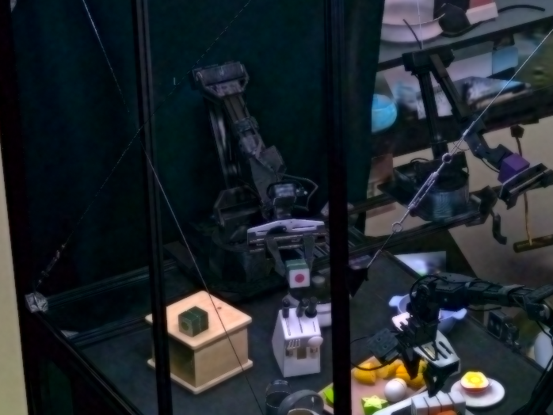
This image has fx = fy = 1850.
Q: How distant is the white knife block at 303,355 from point 92,194?
A: 0.58 metres
Q: So how far away from us is the white knife block at 303,355 in this picture?
A: 3.57 metres
Q: What's the z-distance of point 503,332 from the camera?
A: 3.66 metres
Q: Is point 247,285 set back farther from the camera than point 335,206? Return a boolean.
A: true
